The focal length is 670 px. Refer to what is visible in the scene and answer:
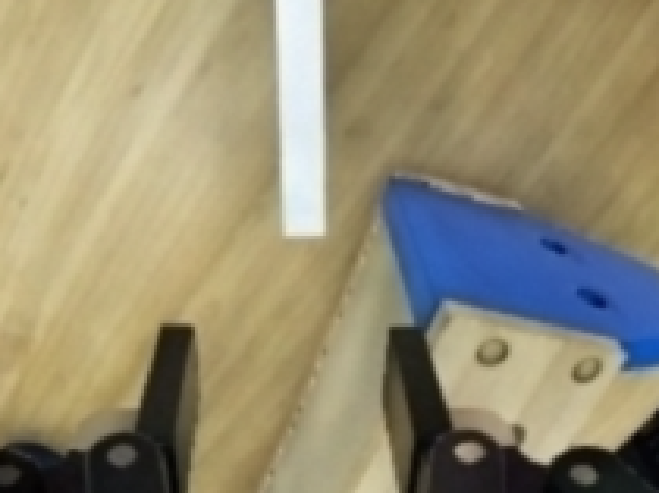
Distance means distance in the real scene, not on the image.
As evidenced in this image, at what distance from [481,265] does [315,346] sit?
13.3cm

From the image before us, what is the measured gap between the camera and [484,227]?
0.901 feet

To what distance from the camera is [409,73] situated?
0.927ft

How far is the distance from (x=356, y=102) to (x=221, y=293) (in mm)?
117

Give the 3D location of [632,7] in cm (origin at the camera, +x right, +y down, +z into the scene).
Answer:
(14.1, -10.5, 27.3)

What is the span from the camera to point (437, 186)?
0.980ft

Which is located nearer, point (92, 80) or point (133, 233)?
point (92, 80)

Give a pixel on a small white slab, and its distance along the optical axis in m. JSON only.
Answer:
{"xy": [302, 108], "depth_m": 0.195}

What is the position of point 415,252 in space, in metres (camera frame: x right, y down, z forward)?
(0.030, 0.002, 0.236)

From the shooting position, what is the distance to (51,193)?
299 millimetres

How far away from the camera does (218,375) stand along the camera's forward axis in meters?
0.356

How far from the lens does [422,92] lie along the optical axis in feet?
0.942

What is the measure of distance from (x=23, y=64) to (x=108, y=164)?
61 millimetres

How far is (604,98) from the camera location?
0.963 feet

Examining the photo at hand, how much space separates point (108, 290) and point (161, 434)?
0.766 ft

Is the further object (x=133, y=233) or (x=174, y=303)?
(x=174, y=303)

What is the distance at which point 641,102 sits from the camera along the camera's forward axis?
0.295m
